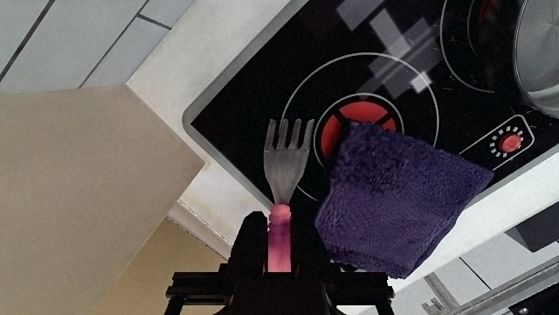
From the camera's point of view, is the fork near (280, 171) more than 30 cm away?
No
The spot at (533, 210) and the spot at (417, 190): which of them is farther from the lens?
The spot at (533, 210)
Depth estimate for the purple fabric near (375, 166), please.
14.6 cm
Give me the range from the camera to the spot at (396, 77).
14.0 cm
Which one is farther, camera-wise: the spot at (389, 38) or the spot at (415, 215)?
The spot at (415, 215)
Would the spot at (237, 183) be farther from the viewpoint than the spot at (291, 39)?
Yes
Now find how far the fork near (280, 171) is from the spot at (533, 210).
21.4 cm
